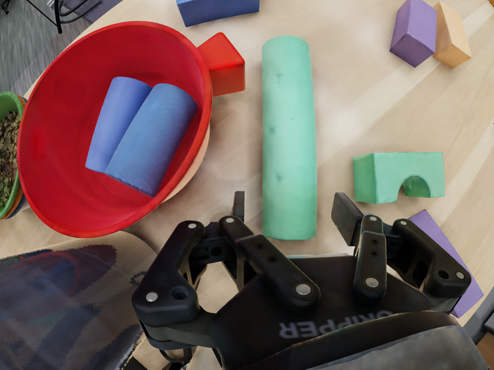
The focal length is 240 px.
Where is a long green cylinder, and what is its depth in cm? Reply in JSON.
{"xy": [296, 214], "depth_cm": 15.2}
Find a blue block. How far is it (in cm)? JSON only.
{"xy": [143, 170], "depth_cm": 13.8}
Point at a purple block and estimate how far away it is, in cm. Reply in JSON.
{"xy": [412, 50], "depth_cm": 16.9}
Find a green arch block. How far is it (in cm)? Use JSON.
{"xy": [369, 181], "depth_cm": 16.1}
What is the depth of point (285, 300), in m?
0.07
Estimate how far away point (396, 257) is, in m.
0.11
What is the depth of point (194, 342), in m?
0.07
